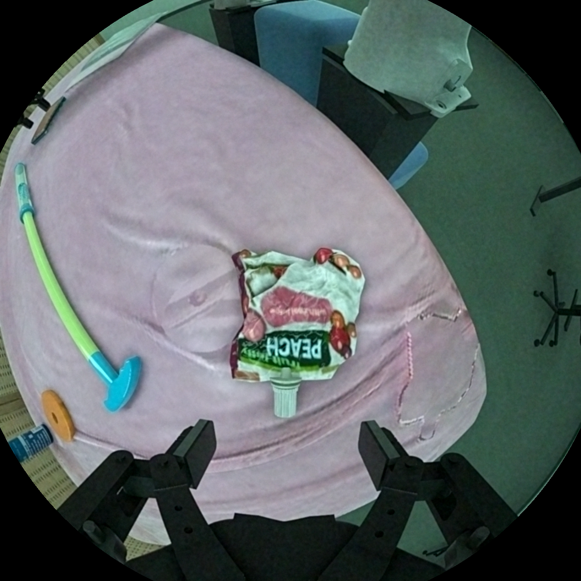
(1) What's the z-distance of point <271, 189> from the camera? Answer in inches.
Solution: 6.8
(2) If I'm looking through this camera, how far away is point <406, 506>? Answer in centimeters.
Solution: 3.5
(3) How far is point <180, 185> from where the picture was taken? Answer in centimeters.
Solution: 17.3
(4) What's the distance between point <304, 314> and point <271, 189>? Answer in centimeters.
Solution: 10.7
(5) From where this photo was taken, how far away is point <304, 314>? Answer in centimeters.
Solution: 14.8
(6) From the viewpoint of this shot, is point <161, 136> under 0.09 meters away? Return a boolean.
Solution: false
